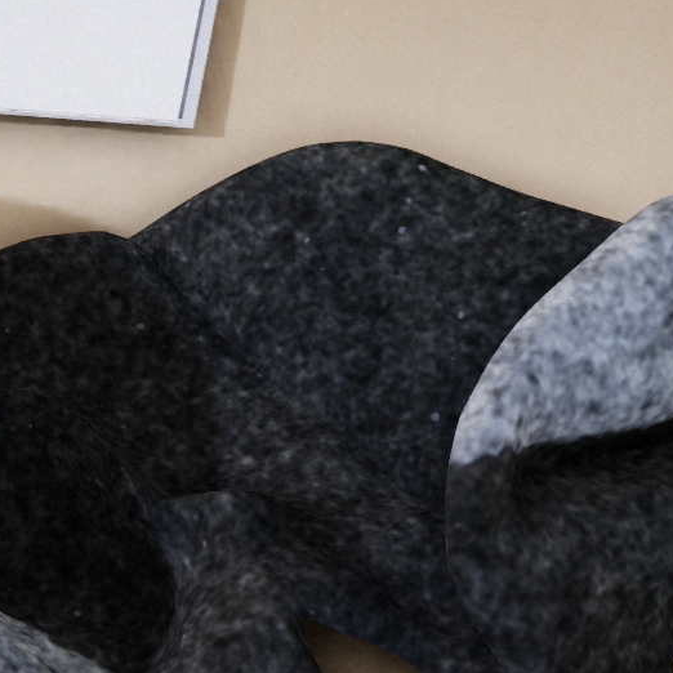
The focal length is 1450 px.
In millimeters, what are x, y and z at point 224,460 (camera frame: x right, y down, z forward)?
(-14, 15, 177)

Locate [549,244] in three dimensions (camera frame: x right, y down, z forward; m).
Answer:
(0.026, -0.011, 0.182)

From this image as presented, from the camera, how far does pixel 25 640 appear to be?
15.8 cm

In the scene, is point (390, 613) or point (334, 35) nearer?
point (390, 613)

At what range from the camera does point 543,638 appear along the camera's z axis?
13.3 centimetres

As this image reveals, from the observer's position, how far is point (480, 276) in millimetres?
181

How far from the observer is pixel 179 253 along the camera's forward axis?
19.0 cm

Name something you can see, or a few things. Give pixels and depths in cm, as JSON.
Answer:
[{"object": "sock", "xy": [311, 351], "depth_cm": 18.1}]

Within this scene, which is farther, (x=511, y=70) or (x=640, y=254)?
(x=511, y=70)

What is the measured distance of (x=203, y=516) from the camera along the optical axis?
0.531 feet

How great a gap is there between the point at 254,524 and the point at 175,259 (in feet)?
0.146

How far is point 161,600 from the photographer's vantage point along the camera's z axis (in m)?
0.166

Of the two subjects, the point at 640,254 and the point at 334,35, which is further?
the point at 334,35

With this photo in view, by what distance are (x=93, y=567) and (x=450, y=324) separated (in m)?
0.052

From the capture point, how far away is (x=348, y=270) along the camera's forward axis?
0.183m

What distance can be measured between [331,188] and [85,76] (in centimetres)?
4.6

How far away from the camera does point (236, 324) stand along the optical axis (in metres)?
0.186
